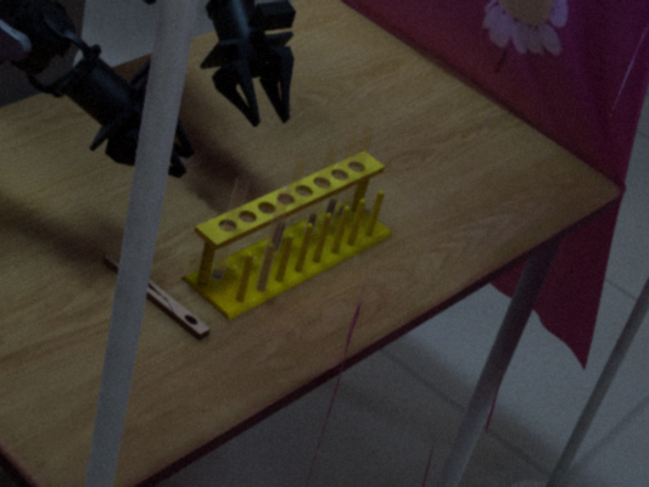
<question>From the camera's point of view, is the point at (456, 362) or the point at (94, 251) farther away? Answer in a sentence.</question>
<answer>Of the pair the point at (94, 251) and the point at (456, 362), the one farther out is the point at (456, 362).</answer>
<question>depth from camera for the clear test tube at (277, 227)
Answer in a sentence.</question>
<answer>The z-distance from the camera to the clear test tube at (277, 227) is 1.58 metres.</answer>
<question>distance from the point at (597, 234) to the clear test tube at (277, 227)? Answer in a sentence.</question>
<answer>A straight line from the point at (597, 234) to the clear test tube at (277, 227) would be 0.69 metres long.</answer>
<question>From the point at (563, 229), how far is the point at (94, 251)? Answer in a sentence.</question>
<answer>The segment joining the point at (563, 229) and the point at (94, 251) has a length of 0.66 metres.</answer>
